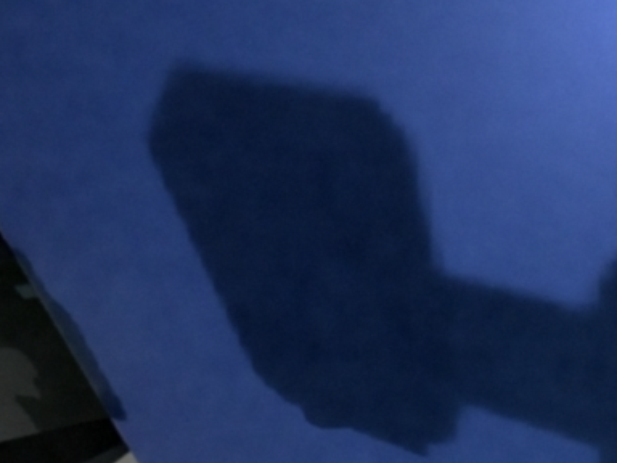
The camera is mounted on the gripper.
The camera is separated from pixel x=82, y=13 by 0.09 m.
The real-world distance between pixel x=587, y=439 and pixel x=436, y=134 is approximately 0.05 m.
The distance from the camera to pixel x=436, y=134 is 0.06 m.
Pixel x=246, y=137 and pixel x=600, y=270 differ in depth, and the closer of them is pixel x=600, y=270.
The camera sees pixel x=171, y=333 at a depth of 0.13 m.
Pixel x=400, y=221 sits 0.07 m from the camera.
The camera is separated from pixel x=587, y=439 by 0.07 m.
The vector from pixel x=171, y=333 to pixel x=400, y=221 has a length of 0.07 m.
